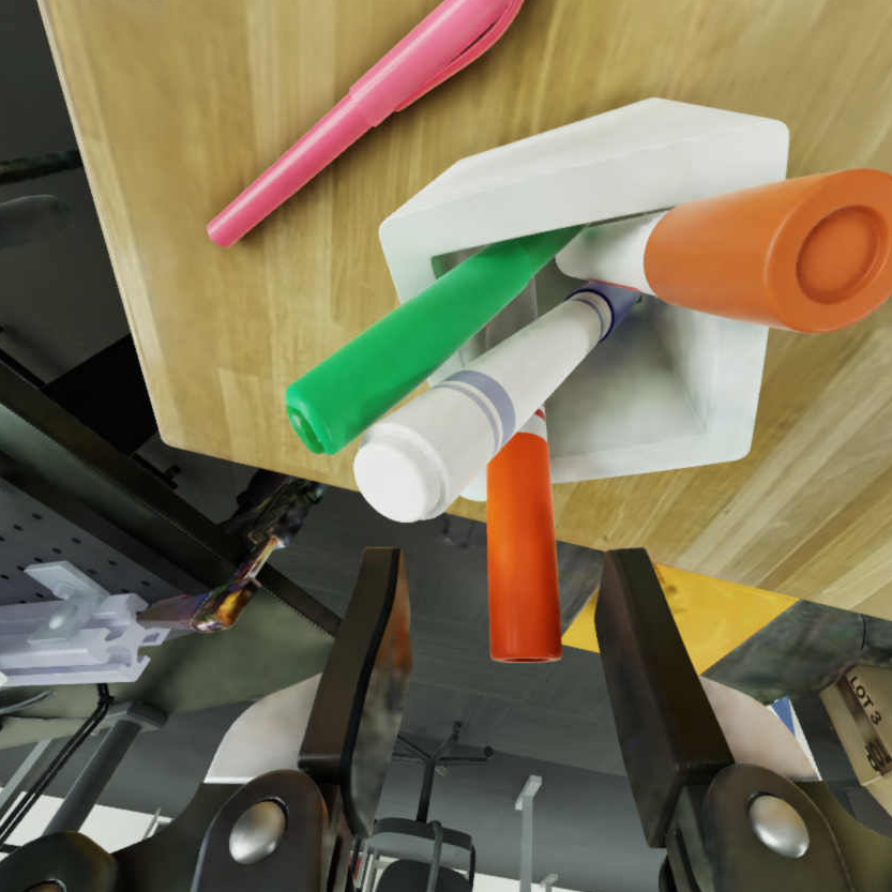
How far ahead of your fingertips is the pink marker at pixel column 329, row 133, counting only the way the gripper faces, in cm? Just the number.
11.2
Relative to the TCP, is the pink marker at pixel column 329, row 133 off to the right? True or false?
False.
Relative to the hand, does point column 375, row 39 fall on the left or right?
left
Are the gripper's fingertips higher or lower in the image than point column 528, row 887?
Higher.
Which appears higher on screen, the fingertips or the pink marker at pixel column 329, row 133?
The pink marker at pixel column 329, row 133.
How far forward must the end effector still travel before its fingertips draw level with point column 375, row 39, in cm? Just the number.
11.8
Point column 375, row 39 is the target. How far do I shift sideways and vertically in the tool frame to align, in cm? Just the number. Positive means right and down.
-3.7, -10.6
